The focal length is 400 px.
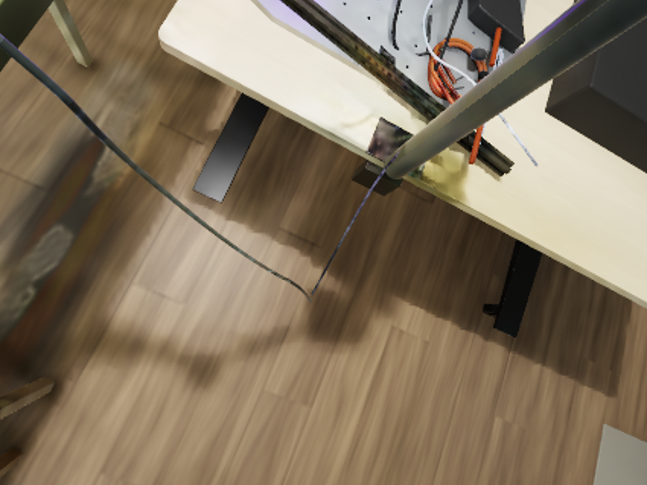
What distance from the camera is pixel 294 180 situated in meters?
1.280

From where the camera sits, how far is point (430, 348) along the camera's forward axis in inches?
52.05

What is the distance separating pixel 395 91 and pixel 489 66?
0.528ft

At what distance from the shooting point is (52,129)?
3.645ft

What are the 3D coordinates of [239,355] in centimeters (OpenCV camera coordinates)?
(-23.8, 32.1, 116.0)

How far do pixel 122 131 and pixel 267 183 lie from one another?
44.0 centimetres

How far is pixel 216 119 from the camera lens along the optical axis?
4.067ft

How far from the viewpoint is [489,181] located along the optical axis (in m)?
0.591

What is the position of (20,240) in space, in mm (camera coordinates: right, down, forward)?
(-787, -6, 1054)

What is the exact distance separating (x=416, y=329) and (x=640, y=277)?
0.742 m

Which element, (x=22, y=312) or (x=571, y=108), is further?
(x=22, y=312)

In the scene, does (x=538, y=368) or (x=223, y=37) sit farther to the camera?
(x=538, y=368)

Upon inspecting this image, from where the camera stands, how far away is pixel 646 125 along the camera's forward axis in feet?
1.917

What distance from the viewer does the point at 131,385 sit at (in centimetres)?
107.7

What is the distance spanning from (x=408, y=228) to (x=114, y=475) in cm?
108.7

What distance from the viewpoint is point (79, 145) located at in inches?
44.26

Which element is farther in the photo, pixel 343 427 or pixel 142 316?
pixel 343 427
